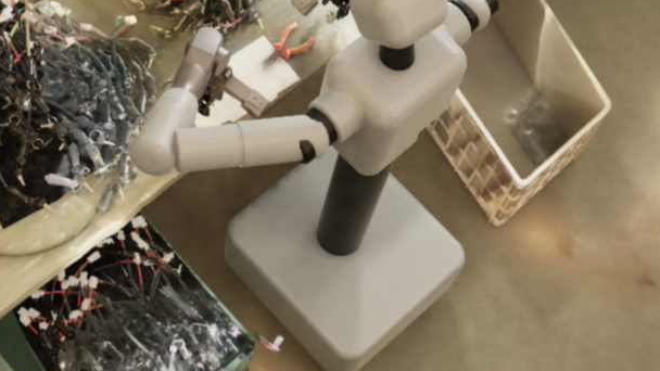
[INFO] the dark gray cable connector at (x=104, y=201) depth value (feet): 9
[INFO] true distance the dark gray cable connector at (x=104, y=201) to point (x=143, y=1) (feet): 2
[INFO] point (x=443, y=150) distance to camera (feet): 12
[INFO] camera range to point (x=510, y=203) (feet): 12
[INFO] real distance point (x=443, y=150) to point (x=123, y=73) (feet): 4
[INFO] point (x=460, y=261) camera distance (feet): 11
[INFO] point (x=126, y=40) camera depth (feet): 10
